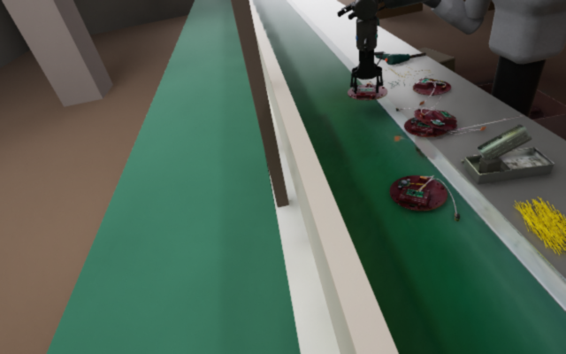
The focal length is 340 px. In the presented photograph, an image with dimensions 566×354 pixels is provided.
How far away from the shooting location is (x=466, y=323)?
0.551 meters

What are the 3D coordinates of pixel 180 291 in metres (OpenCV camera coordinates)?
(-0.205, 0.230, 0.689)

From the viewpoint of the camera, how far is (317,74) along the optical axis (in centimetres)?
150.0

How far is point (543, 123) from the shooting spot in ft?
5.330

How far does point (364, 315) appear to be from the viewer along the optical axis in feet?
0.864

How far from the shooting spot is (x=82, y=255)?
74.51 inches

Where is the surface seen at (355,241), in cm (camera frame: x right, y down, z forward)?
(15.3, 13.5, 72.3)

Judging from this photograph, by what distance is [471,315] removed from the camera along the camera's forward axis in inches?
22.06

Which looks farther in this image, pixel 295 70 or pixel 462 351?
pixel 295 70

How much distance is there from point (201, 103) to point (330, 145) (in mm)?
678

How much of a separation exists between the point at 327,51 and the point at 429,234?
4.141 ft

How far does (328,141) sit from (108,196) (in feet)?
6.012

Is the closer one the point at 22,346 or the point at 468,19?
the point at 468,19

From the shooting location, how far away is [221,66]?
1.797 m

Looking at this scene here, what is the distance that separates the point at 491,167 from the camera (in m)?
0.774

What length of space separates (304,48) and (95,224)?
1.614 metres

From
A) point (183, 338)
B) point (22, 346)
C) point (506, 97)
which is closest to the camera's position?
point (183, 338)
